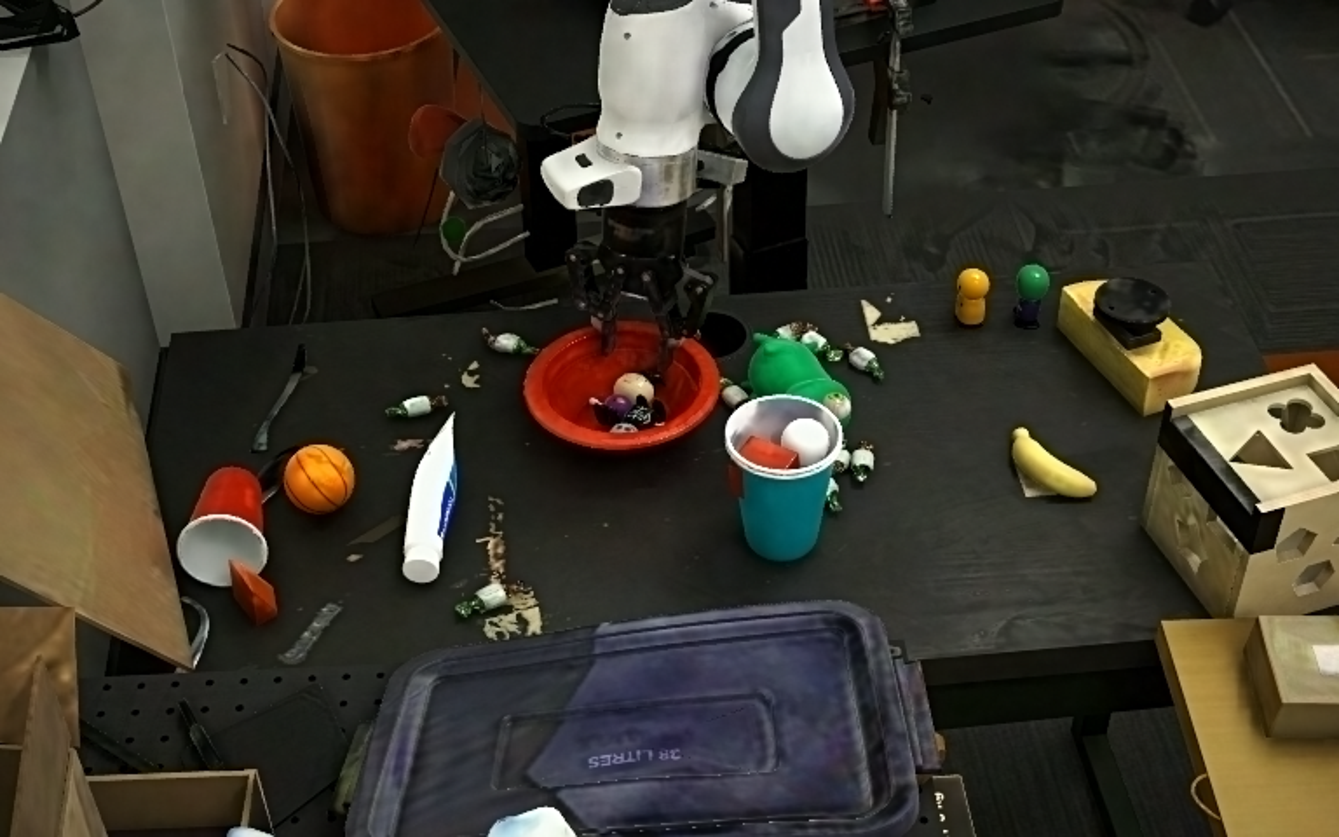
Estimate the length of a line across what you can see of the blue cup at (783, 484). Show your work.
Actual size ≈ 14.0 cm
Opposite edges: (783, 396), (783, 561)
Apparent size = 561 - 396 = 165 px
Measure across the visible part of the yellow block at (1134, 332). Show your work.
Actual size ≈ 9.7 cm
Opposite edges: (1096, 369), (1169, 299)
Apparent size = √((1169 - 1096)² + (369 - 299)²) = 101 px
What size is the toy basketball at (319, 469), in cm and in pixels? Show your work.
Actual size ≈ 6.0 cm
Opposite edges: (319, 445), (319, 514)
Apparent size = 514 - 445 = 69 px
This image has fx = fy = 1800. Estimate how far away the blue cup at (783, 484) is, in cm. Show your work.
Distance = focal length · actual size / apparent size = 1800 · 14.0 / 165 = 152.7 cm
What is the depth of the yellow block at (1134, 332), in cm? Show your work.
Distance = focal length · actual size / apparent size = 1800 · 9.7 / 101 = 172.9 cm
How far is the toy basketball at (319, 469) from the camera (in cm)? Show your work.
Distance = focal length · actual size / apparent size = 1800 · 6.0 / 69 = 156.5 cm
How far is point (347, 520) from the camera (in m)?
1.576
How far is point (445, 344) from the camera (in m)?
1.759
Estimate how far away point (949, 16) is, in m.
1.855
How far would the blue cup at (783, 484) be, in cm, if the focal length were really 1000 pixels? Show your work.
Distance = focal length · actual size / apparent size = 1000 · 14.0 / 165 = 84.8 cm
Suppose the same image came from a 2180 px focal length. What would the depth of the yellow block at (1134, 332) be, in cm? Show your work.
Distance = focal length · actual size / apparent size = 2180 · 9.7 / 101 = 209.4 cm
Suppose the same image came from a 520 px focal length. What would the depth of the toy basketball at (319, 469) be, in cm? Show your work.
Distance = focal length · actual size / apparent size = 520 · 6.0 / 69 = 45.2 cm
